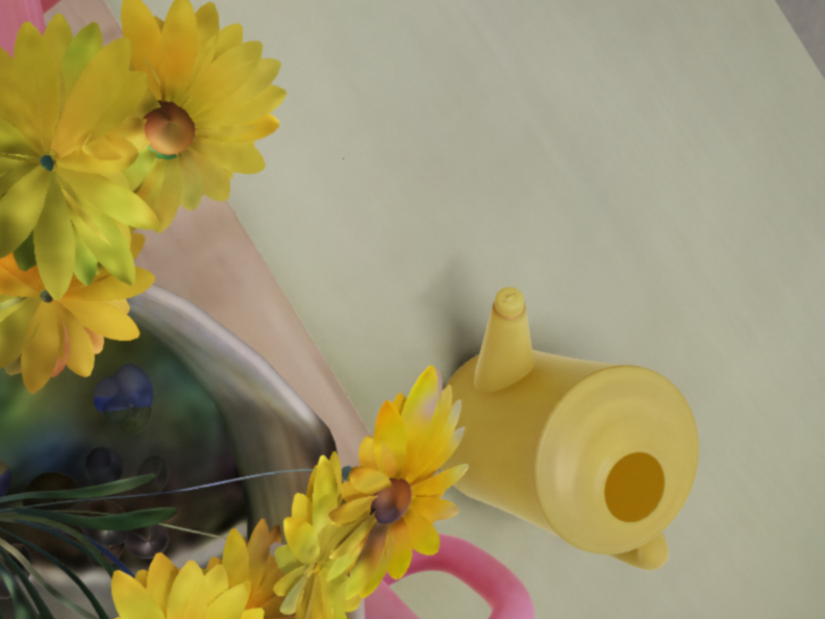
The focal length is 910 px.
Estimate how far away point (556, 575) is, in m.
0.588
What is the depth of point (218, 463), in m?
0.262
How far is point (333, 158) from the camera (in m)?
0.520
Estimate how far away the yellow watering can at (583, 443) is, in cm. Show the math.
True size ≈ 14.2 cm
Edges: (455, 372), (686, 500)
Apparent size = √((686 − 455)² + (500 − 372)²) = 264 px
Depth = focal length × true size ÷ apparent size = 910 × 14.2 ÷ 264 = 48.9 cm
